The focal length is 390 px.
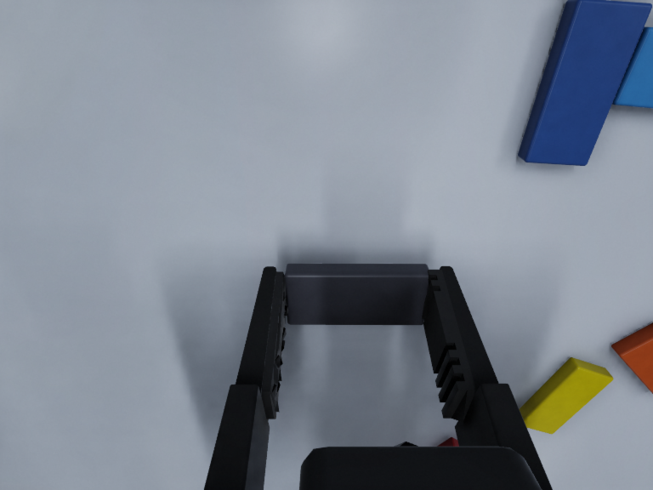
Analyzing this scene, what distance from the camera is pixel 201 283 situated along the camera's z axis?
0.152m

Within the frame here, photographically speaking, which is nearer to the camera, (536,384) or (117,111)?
(117,111)

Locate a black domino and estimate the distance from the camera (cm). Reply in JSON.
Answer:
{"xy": [400, 295], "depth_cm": 11.5}

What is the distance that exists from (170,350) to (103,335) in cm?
2.9

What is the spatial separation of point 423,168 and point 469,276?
0.162 ft

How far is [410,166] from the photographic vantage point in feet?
0.417

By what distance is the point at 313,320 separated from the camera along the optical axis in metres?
0.120

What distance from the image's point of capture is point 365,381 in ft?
0.591

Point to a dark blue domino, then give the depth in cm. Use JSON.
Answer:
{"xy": [557, 110], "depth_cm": 11.1}

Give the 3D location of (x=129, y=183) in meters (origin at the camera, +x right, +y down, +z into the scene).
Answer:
(-0.067, -0.021, 0.131)

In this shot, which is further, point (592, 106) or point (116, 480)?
point (116, 480)

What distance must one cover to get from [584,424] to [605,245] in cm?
10.8

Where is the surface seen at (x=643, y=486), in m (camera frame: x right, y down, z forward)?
(0.184, 0.140, 0.223)

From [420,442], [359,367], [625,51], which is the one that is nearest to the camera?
[625,51]

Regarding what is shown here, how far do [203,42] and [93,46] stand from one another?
0.032 meters

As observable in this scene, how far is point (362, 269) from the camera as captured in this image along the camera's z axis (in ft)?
0.373

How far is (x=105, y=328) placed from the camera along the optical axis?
0.164 m

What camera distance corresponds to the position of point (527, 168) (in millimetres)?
127

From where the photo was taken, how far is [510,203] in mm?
134

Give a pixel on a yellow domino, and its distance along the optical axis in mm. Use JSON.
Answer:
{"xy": [541, 408], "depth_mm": 178}
